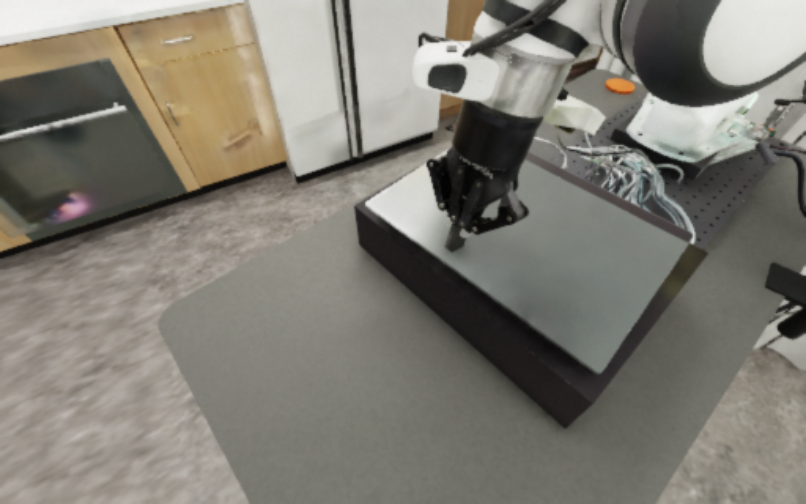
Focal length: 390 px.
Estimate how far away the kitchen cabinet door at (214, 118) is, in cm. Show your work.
True size ≈ 59.0 cm
Edges: (196, 55), (231, 177)
Size in pixels = sqrt((231 - 196)^2 + (177 - 55)^2) = 127 px
Depth = focal length * true size / size in pixels = 390 * 59.0 / 127 = 181.2 cm
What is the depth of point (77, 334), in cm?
157.4
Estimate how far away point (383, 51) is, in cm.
176.7
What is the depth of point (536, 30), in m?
0.284
